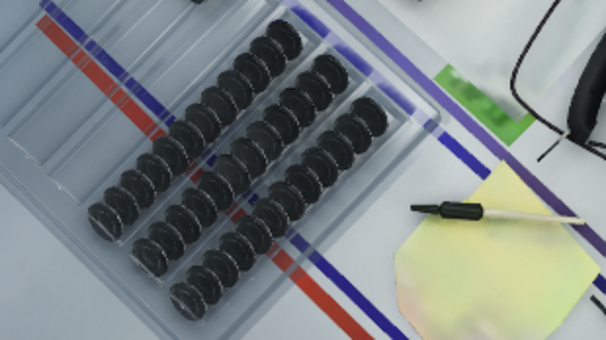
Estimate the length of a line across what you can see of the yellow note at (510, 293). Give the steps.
Real span ~ 13.0 cm
Edge pixels: (397, 285), (580, 298)
Apparent span = sqrt((580 - 397)**2 + (298 - 285)**2) = 183 px
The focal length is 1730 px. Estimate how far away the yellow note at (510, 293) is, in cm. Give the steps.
Distance = focal length * real span / apparent span = 1730 * 13.0 / 183 = 122.9 cm
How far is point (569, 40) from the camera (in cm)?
127.1
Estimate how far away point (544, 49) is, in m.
1.272
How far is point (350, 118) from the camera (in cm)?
125.1
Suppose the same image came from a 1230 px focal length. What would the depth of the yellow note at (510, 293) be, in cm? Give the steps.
Distance = focal length * real span / apparent span = 1230 * 13.0 / 183 = 87.4 cm
